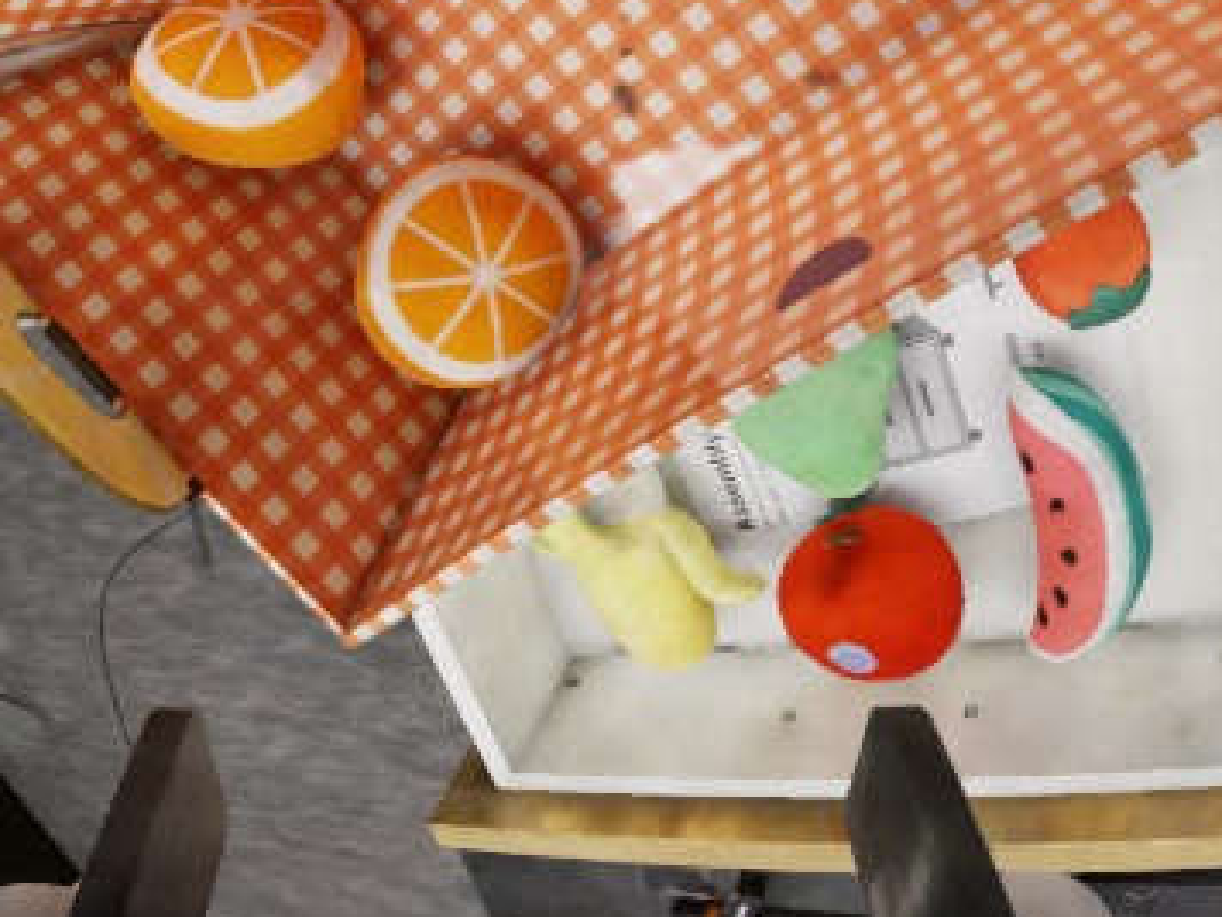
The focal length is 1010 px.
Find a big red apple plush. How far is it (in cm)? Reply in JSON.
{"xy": [846, 609], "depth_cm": 40.2}
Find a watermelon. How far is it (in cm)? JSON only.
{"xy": [1113, 527], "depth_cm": 34.8}
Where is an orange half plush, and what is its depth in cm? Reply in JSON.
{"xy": [293, 80], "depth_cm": 20.8}
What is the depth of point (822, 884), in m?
0.585
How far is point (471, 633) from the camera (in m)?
0.493
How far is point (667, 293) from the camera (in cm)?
21.6
